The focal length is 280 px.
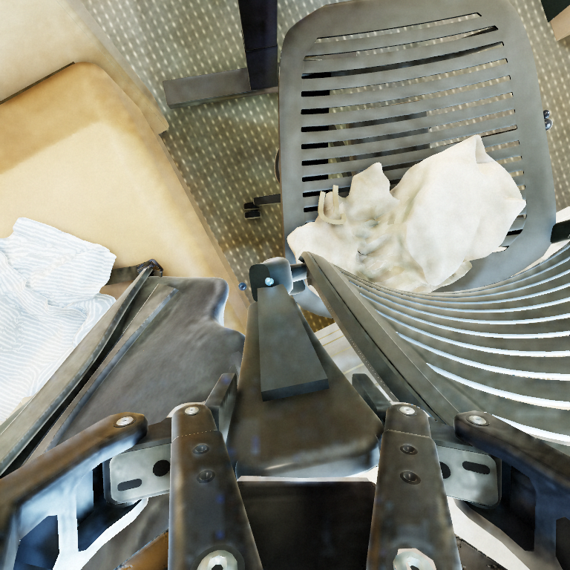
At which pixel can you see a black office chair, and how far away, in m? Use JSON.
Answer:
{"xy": [330, 421], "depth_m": 0.092}

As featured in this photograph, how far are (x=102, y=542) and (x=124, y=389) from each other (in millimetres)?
249

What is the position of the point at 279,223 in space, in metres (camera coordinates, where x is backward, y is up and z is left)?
(-0.888, 0.195, 0.018)

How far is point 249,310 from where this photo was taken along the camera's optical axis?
11.05 inches

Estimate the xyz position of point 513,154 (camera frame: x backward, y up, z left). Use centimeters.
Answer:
(-48.2, 22.5, -39.2)

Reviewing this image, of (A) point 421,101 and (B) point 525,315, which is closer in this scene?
(B) point 525,315

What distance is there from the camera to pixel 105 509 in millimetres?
79

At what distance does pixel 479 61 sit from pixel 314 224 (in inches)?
14.91

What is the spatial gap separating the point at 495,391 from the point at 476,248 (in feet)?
1.111

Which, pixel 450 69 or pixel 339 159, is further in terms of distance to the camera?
pixel 339 159

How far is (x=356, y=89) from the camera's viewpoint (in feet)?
2.806

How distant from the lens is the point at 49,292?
16.97 inches

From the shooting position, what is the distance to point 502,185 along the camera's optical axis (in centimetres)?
43.4

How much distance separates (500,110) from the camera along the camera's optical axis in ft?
1.547

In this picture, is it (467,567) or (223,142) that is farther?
(223,142)

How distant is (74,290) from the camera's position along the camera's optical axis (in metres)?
0.429

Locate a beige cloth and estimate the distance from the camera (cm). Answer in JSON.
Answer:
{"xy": [401, 241], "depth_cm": 43.8}

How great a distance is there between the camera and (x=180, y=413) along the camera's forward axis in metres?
0.087

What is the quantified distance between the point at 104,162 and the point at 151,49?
603 mm
